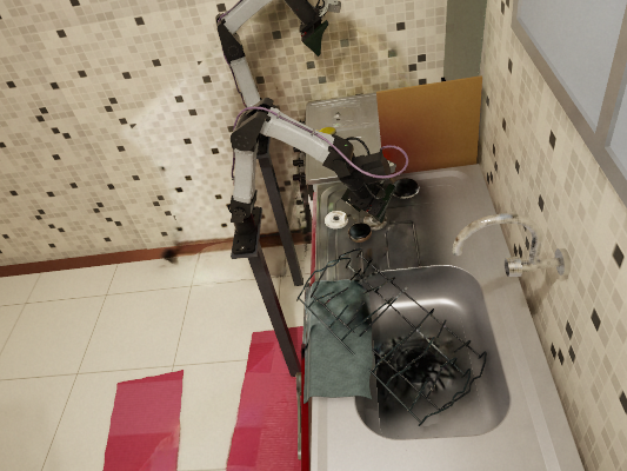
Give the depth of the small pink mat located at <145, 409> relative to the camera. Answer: 220 centimetres
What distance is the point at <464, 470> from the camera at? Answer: 104 centimetres
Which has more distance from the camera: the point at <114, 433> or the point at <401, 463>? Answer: the point at <114, 433>
